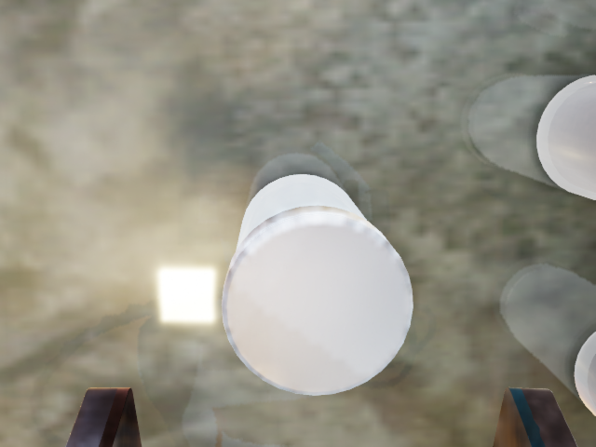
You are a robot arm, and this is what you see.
### distance camera the surface at <351, 335>
Options: 15.9 cm | 24.7 cm
15.9 cm

### distance camera the surface at <335, 376>
Options: 9.9 cm | 16.1 cm
16.1 cm

### distance camera the surface at <273, 330>
Options: 8.0 cm | 31.0 cm | 60.7 cm | 15.8 cm
15.8 cm

### distance camera the surface at <229, 291>
Options: 15.6 cm | 24.8 cm
15.6 cm

### distance camera the surface at <372, 283>
Options: 15.7 cm | 32.6 cm
15.7 cm

